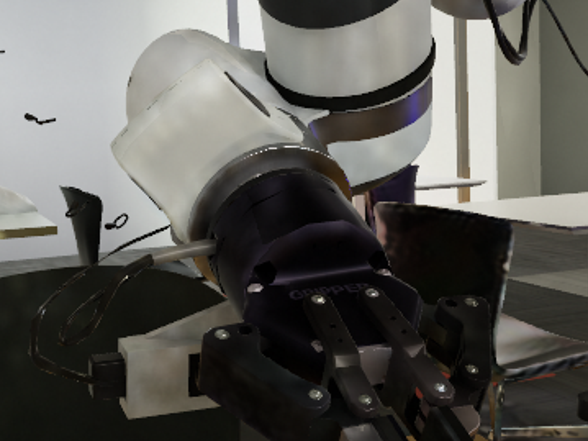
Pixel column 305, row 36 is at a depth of 50.3 cm.
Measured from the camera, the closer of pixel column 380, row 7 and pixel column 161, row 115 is pixel column 161, row 115.
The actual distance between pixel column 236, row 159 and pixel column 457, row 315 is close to 12.6 cm.
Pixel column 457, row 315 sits 40.8 cm from the camera.
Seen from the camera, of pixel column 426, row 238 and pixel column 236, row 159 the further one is pixel column 426, row 238.
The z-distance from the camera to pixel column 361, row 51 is 50.2 cm.
